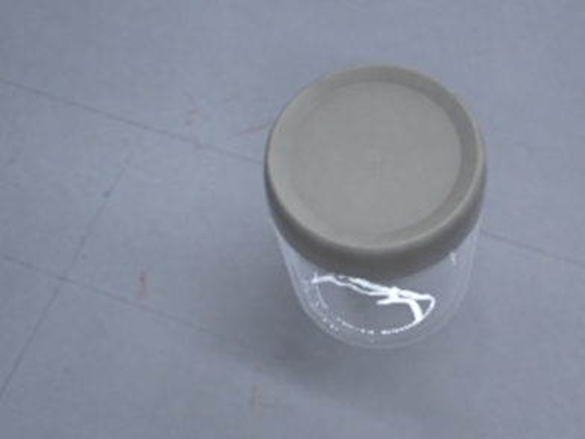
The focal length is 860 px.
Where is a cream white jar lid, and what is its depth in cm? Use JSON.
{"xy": [408, 181], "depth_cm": 30.6}
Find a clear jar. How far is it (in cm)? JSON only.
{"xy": [439, 291], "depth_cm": 34.0}
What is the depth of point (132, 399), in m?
0.394
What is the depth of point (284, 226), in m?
0.309
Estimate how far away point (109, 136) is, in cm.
45.5
